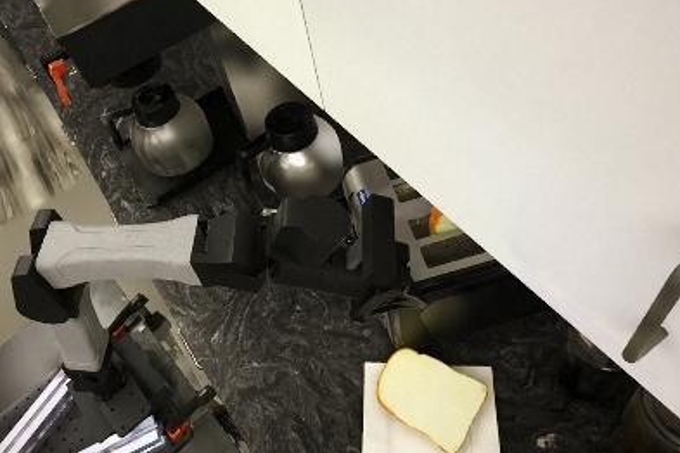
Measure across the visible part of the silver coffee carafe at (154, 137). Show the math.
Real size: about 21.0 cm
Edge pixels: (116, 143), (210, 129)
Apparent size = sqrt((210 - 116)^2 + (143 - 129)^2) = 95 px
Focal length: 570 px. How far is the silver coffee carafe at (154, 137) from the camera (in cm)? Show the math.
Depth = focal length * real size / apparent size = 570 * 21.0 / 95 = 126.0 cm
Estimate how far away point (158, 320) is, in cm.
123.5
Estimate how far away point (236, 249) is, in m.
0.59
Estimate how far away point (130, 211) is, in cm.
119.8
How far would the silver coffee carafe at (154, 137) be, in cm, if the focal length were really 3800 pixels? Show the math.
Depth = focal length * real size / apparent size = 3800 * 21.0 / 95 = 840.0 cm
